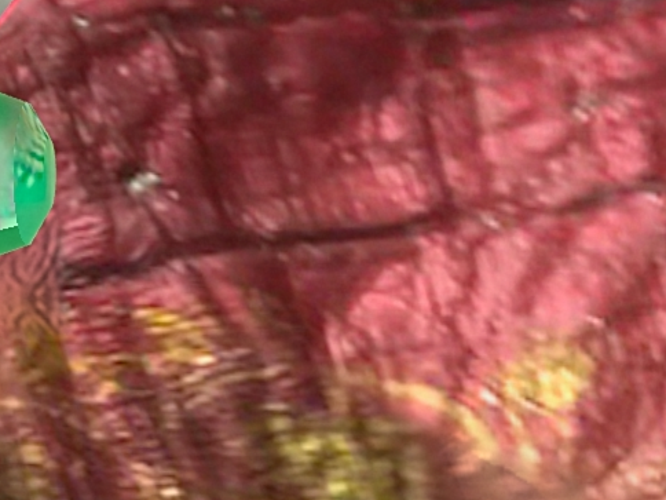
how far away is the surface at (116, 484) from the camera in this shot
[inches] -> Roughly 10.8in
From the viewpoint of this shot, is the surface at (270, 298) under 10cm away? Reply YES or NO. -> NO
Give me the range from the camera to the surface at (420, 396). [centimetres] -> Roughly 26.9cm
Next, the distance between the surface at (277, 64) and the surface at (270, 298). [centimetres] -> Roughly 4.6cm
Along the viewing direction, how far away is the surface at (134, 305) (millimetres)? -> Roughly 260mm
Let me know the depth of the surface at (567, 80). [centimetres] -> Roughly 25.1cm
